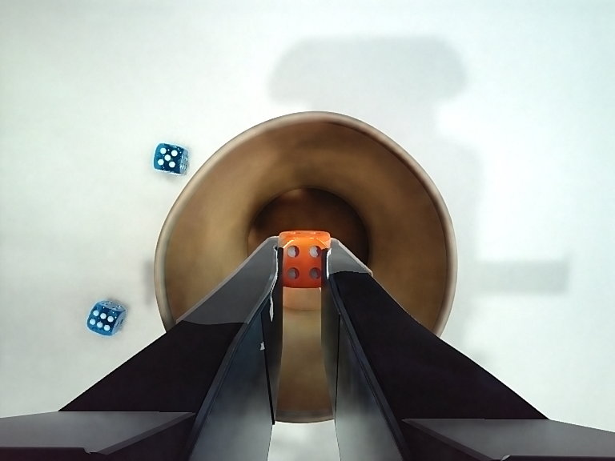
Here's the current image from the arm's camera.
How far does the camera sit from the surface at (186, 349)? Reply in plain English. Relative to the camera, the surface at (186, 349) sits at a depth of 0.064 metres.
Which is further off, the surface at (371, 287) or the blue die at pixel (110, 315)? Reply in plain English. Ranking the surface at (371, 287) and the blue die at pixel (110, 315) by depth, the farther comes out as the blue die at pixel (110, 315).
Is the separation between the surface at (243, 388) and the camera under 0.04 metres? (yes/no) no
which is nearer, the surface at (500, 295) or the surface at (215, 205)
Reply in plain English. Of the surface at (500, 295) and the surface at (215, 205), the camera is closer to the surface at (215, 205).
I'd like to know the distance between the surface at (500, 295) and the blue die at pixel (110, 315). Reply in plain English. As the crow flies, the surface at (500, 295) to the blue die at pixel (110, 315) is 0.169 metres.
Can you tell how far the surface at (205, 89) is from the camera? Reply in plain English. Along the camera's viewing axis, the surface at (205, 89) is 0.212 metres out.
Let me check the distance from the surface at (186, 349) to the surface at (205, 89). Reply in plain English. The surface at (205, 89) lies at a distance from the surface at (186, 349) of about 0.170 metres.
